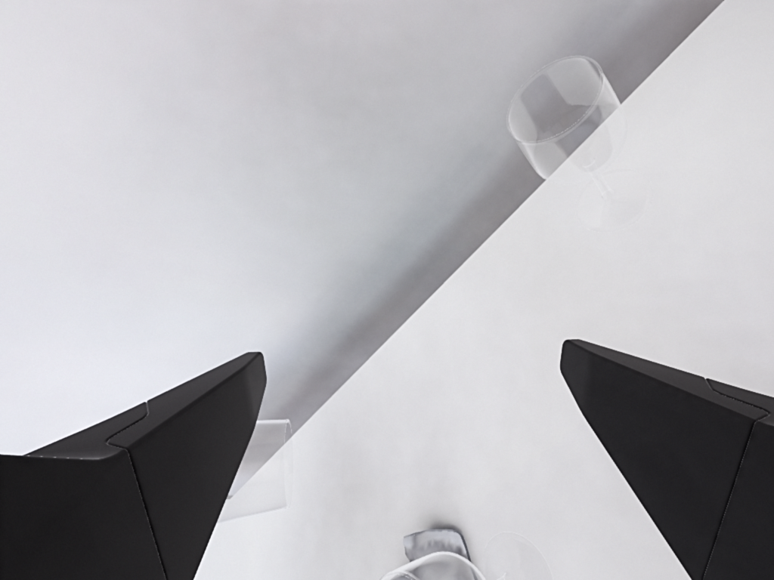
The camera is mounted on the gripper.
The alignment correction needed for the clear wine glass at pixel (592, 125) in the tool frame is 11 cm right and 8 cm up.
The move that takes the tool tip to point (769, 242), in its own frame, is 23 cm right, 1 cm up and 12 cm forward.
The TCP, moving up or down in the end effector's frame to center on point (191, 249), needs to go 4 cm down.
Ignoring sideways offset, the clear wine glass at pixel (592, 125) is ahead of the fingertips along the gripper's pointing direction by 12 cm.
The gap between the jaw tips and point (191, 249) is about 45 cm.
